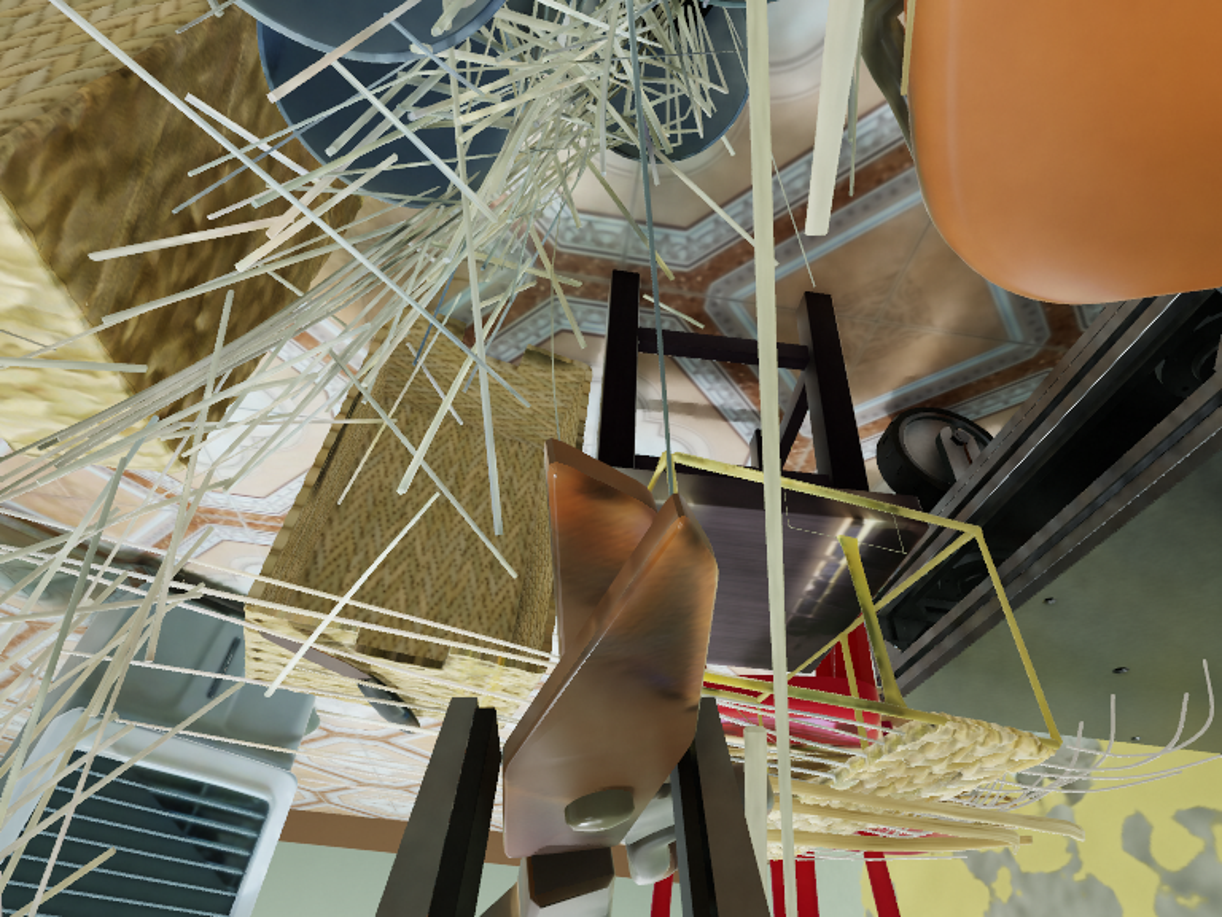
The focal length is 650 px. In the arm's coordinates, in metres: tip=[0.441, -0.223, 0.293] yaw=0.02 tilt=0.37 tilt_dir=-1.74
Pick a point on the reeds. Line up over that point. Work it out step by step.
Reeds: at (151, 401)
Going straight down, the gripper lands at: (651, 23)
Error right in the picture ≈ -0.165 m
Error up in the picture ≈ -0.051 m
Picture right, in the arm's axes = (cos(yaw), sin(yaw)) = (cos(0.02), sin(0.02)) = (1.000, 0.020)
Picture up, in the arm's axes = (-sin(yaw), cos(yaw)) = (-0.020, 1.000)
Move = error right × picture right + error up × picture up = -0.165 × (1.000, 0.020) + (-0.051) × (-0.020, 1.000) = (-0.164, -0.054) m
New position = tip + move = (0.441, -0.223) + (-0.164, -0.054) = (0.277, -0.277) m
Distance to move = √((-0.164)² + (-0.054)²) = 0.173 m
Already lined up (within 0.02 m)? 0.173 ≥ 0.02, so no
